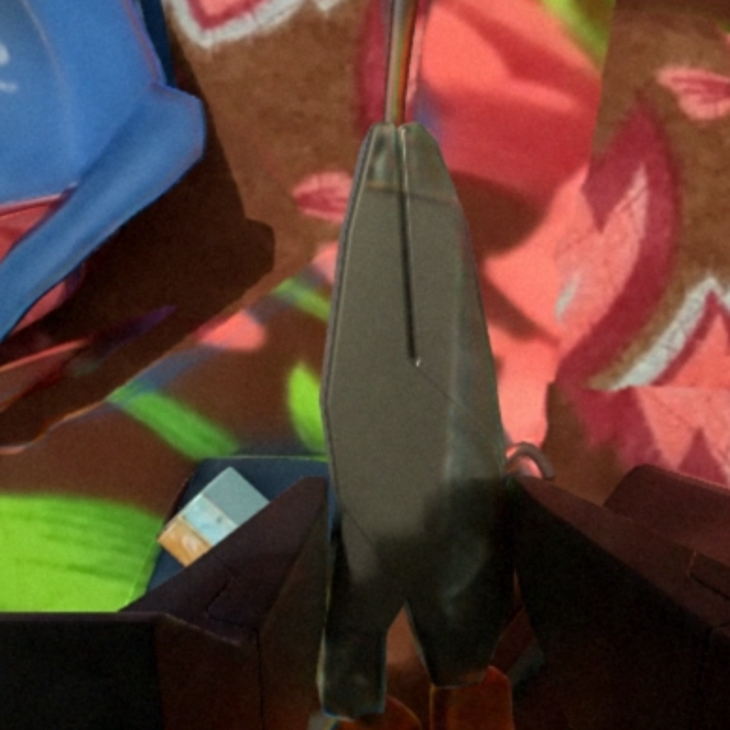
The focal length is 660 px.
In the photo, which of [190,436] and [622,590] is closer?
[622,590]

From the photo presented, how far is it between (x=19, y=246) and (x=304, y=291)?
92mm

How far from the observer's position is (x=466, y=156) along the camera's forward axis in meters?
0.239

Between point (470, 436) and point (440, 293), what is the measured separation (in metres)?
0.022

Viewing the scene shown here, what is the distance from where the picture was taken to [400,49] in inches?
9.23

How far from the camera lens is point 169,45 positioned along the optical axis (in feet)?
0.749

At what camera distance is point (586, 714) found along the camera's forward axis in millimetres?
81

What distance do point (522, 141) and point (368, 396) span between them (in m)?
0.173

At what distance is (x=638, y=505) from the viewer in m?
0.219

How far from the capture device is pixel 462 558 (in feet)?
0.339

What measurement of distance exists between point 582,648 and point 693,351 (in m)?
0.193

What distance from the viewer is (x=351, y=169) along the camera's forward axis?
0.774 feet

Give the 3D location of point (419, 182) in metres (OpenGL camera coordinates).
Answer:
(0.008, 0.027, -0.101)

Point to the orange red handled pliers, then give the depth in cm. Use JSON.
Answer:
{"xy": [410, 505], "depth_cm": 10.2}

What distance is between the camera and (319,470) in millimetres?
226

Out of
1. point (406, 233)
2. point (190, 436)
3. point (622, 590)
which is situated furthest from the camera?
point (190, 436)

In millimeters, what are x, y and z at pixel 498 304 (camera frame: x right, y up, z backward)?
(47, 21, -240)

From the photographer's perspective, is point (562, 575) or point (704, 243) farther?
point (704, 243)
